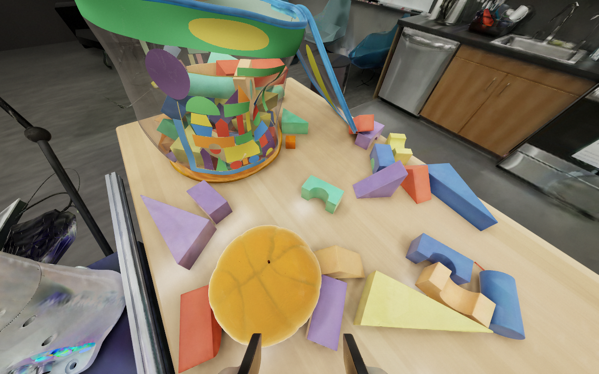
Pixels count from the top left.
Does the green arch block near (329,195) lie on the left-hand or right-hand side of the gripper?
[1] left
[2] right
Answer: [2]
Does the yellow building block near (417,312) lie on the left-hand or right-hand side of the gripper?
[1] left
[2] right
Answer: [2]
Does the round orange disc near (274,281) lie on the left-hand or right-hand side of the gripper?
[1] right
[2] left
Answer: [2]
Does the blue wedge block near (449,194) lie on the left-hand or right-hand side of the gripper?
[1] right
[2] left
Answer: [1]
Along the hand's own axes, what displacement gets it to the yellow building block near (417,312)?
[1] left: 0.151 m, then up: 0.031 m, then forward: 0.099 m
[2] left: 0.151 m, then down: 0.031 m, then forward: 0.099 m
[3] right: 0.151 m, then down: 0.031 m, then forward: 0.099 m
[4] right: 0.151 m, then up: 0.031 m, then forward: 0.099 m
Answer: [3]
